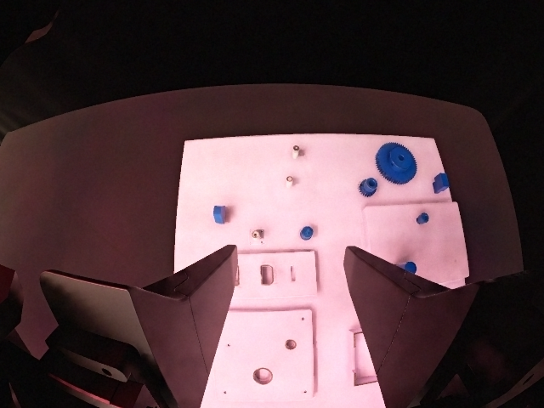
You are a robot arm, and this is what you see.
> Tell me the depth offset from pixel (104, 299) to the small blue gear at (369, 189). (Unit: metres) Number only.
0.253
> Depth to pixel (36, 322), please. (Unit: metres) Number only.
0.251
> Please estimate how far the small blue gear at (369, 189) lies from the blue disc at (398, 155). (Unit: metres) Number only.
0.068
> Find the real distance, not the image one, between the blue block at (437, 184) and pixel (276, 219). (Unit: metres) Number only.
0.228
> How far into the scene is the blue disc at (398, 155), counting from the camera, in metres? Number only.
0.299
> Give the depth of the blue block at (437, 184) relative to the camera. (Unit: metres) Number only.
0.293
> Quick one: depth of pixel (297, 284), in metres? Number only.
0.264
> what is distance between pixel (104, 299) and pixel (297, 284)
(Unit: metres) Number only.
0.245
